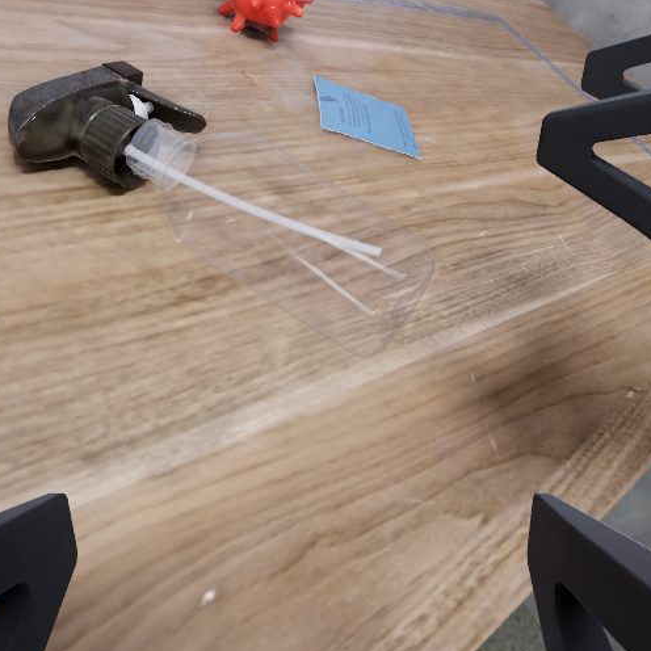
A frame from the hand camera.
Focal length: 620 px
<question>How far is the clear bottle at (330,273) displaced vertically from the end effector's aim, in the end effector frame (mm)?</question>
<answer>up by 3 mm</answer>
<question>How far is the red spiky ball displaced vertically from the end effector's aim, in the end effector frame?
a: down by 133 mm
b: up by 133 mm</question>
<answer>b</answer>
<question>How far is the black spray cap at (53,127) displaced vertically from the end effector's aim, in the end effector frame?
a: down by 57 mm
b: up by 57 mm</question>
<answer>b</answer>
